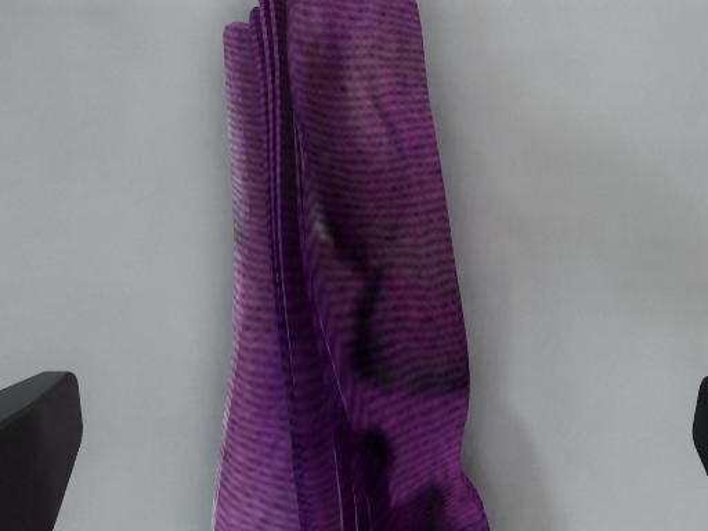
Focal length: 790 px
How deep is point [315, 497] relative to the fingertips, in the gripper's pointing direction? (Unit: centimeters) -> 2.0
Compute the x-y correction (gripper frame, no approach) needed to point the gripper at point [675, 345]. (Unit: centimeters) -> right: 6.6 and down: 1.8
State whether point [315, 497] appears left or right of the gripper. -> left
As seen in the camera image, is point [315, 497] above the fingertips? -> no
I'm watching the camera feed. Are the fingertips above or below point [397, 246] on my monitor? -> below
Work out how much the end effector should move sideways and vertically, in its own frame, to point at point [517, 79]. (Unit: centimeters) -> right: 3.3 and up: 3.6
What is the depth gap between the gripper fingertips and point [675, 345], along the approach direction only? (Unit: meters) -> 0.058
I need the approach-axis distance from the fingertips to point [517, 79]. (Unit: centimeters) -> 8.1
